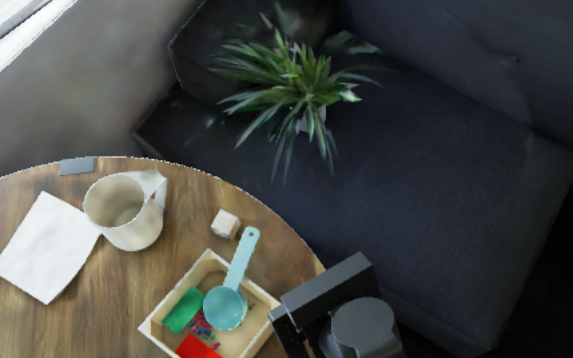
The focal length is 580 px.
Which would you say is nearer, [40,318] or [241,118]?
[40,318]

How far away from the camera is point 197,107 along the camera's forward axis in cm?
176.0

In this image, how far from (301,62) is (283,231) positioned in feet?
2.351

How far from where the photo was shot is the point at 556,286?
1.839m

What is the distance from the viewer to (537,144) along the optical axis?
1651 millimetres

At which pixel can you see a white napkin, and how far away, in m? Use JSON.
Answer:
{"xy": [56, 250], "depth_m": 0.881}

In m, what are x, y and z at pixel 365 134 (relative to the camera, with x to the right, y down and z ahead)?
(0.234, -0.132, 1.682)

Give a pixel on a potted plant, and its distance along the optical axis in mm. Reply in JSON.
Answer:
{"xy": [302, 75], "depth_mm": 1453}

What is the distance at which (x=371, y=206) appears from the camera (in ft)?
5.236

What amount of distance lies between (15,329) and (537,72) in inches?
51.85

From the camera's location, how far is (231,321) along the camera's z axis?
81.4 centimetres

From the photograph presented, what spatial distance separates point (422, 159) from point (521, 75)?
1.185 feet

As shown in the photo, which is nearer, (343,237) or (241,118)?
(343,237)

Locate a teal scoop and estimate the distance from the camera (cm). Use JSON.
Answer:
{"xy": [217, 310], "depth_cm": 82.2}

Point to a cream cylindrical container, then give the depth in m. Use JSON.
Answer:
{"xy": [131, 223], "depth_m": 0.787}

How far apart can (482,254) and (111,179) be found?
1.066 metres

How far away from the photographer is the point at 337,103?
1728 mm

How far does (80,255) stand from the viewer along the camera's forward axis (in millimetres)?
875

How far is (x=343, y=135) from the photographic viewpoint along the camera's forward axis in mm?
1684

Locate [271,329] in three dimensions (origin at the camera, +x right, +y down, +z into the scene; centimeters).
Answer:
(-1.8, 20.4, 79.9)

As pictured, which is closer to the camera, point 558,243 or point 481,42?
point 481,42
